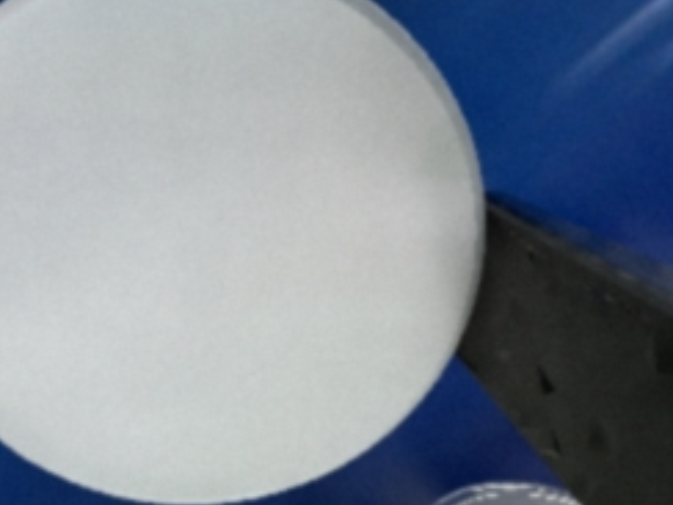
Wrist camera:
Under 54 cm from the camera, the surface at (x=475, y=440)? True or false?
true
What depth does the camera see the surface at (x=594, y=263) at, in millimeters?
Roughly 70 mm.
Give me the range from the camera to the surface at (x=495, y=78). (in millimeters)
Around 166 mm.
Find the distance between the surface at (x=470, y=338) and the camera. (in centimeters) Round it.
The surface at (x=470, y=338) sits about 9 cm away.
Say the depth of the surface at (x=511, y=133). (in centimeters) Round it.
Its depth is about 18 cm.
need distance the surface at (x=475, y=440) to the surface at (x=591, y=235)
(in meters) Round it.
0.18 m
